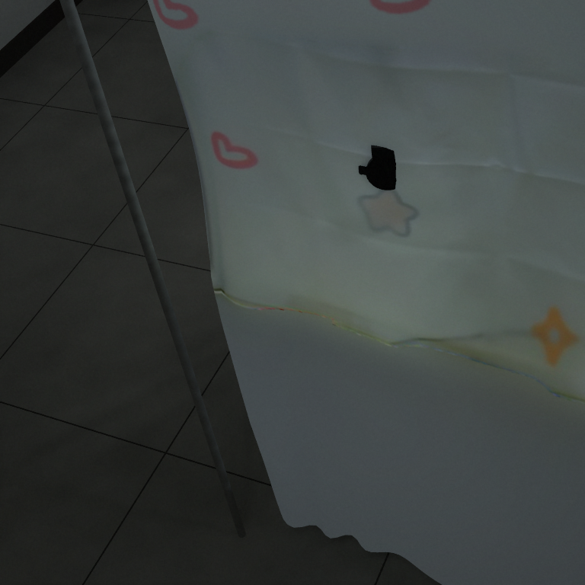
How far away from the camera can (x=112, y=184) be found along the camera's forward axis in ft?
10.559

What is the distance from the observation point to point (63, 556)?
7.403 feet

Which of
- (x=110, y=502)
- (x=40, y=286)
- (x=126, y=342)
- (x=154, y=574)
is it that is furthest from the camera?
(x=40, y=286)

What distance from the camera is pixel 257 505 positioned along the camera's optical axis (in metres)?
2.279

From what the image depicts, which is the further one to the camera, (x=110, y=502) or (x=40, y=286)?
(x=40, y=286)

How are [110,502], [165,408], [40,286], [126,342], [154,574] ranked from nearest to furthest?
[154,574] → [110,502] → [165,408] → [126,342] → [40,286]

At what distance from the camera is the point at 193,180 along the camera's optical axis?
317.4cm

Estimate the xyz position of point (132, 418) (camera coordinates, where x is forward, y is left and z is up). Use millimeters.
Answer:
(2514, 401, -315)

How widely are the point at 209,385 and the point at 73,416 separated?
353 mm

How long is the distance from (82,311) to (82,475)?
1.857 ft

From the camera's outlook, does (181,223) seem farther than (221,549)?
Yes

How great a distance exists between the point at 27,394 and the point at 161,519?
571 mm

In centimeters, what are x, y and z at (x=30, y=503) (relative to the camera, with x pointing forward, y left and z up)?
(237.3, 61.9, -49.9)

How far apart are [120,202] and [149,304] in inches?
19.28

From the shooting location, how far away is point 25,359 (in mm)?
2716

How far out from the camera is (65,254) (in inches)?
118.37

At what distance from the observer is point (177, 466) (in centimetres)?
238.9

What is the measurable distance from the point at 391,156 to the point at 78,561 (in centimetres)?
133.2

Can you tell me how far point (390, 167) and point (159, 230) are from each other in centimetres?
174.0

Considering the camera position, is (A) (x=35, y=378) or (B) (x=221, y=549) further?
(A) (x=35, y=378)

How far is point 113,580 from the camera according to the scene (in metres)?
2.196

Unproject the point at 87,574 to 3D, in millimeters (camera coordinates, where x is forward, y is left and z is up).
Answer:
(2214, 452, -621)

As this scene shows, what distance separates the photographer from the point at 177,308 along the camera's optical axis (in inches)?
109.17
